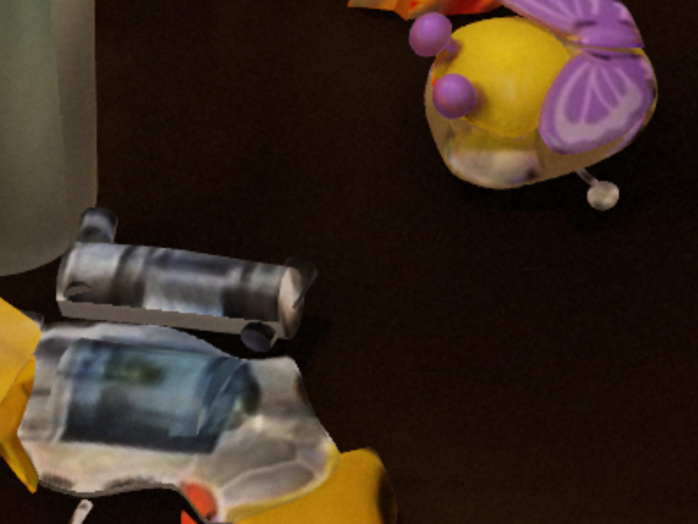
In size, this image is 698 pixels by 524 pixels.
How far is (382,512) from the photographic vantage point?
946 mm

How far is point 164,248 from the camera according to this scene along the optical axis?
39.36 inches

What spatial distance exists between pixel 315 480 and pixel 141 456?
0.132ft

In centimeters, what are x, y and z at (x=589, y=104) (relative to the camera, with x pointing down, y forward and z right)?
(-3.7, 102.3, 5.7)

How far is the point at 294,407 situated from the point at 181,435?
0.086 feet

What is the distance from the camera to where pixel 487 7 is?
109.6 centimetres

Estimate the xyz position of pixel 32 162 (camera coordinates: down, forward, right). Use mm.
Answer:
(-23, 1015, -74)

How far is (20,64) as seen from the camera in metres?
0.99

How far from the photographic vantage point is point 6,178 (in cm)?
101.5

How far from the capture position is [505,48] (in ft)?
3.38

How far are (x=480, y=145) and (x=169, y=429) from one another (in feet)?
0.39

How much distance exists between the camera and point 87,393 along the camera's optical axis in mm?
968

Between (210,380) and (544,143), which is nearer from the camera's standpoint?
(210,380)

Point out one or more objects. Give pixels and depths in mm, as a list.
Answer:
- toy revolver (268,493): 947 mm
- butterfly toy (528,116): 1021 mm

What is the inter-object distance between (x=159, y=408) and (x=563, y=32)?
147 millimetres

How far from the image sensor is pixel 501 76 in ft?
3.36
